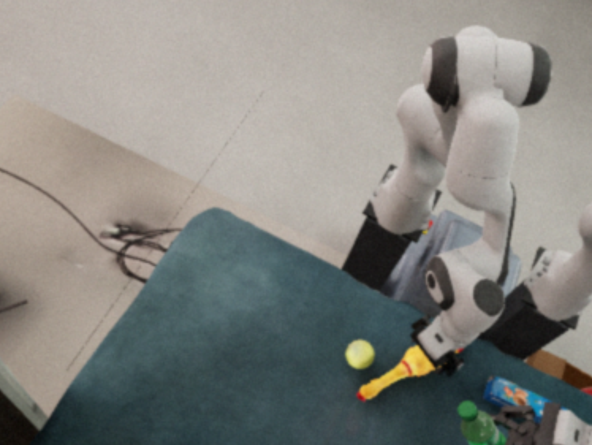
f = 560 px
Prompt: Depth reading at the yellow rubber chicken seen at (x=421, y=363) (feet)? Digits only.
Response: 4.2

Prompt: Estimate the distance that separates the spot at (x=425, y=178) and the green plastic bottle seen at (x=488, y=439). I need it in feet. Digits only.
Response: 2.1

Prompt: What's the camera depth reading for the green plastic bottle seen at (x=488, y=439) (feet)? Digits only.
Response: 3.1

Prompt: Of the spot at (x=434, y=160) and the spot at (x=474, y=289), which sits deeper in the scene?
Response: spot at (x=434, y=160)

